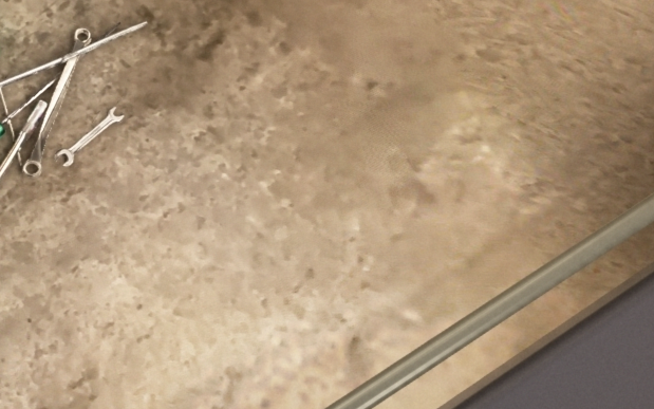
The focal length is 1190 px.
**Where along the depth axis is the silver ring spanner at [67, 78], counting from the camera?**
157 cm

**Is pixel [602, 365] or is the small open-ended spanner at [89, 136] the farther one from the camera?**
the small open-ended spanner at [89, 136]

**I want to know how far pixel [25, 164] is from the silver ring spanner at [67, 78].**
13 cm

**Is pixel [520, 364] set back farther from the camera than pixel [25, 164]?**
no

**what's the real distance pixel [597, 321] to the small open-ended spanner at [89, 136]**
71 cm

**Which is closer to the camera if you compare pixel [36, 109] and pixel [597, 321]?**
pixel [597, 321]

